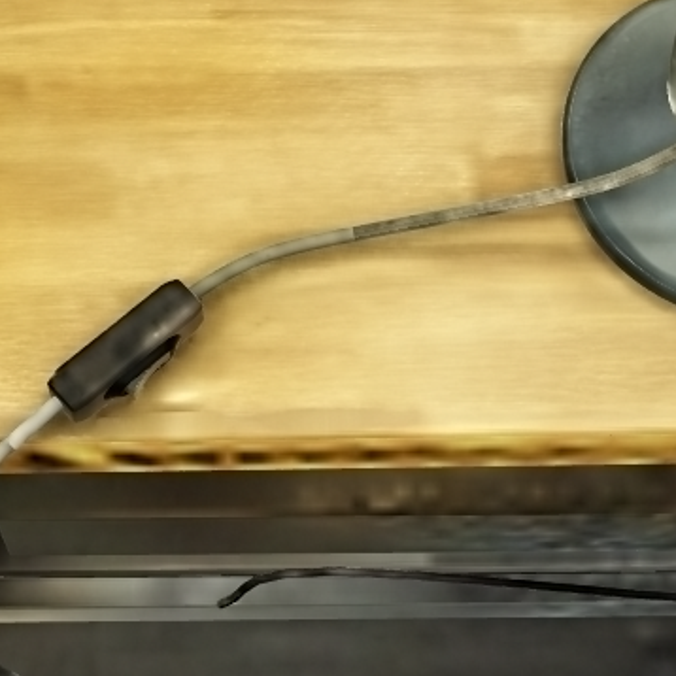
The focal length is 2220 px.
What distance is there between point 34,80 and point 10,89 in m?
0.011

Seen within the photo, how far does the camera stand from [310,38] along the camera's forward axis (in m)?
0.913

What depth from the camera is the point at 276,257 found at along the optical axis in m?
0.867

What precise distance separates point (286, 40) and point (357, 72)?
33mm

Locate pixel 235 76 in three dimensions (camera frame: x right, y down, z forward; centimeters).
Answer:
(-4.2, -10.7, 90.6)

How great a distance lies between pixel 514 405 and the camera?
85.7cm

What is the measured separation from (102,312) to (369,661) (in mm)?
752

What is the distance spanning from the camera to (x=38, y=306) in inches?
34.17

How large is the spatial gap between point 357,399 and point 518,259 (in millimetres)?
87

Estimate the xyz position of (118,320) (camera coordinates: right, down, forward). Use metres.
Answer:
(-0.083, -0.007, 0.845)

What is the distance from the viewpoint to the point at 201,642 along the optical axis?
5.165 ft

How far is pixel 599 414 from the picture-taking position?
33.70 inches

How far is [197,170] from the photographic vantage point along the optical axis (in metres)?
0.890

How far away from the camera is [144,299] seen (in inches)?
33.38
